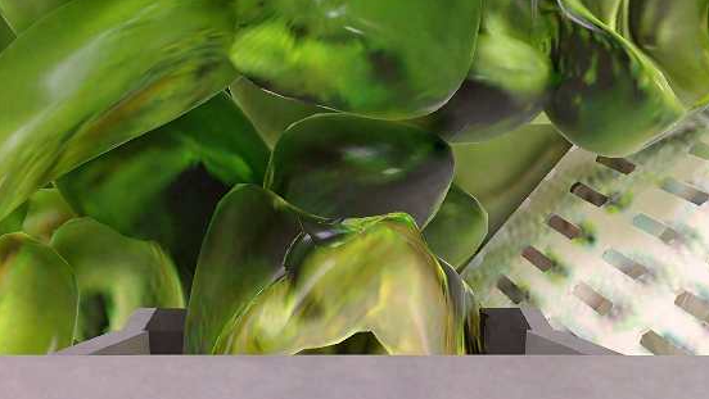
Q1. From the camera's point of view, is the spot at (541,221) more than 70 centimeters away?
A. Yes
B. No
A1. B

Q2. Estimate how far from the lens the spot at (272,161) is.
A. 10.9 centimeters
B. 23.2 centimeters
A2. B

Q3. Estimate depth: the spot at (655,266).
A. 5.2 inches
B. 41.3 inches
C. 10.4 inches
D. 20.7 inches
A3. C

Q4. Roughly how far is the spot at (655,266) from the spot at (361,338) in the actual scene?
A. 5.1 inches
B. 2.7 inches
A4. A

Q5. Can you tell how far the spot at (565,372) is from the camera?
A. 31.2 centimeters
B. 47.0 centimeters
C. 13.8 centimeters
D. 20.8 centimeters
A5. C

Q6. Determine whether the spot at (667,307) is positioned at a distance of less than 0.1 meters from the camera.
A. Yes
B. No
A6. B

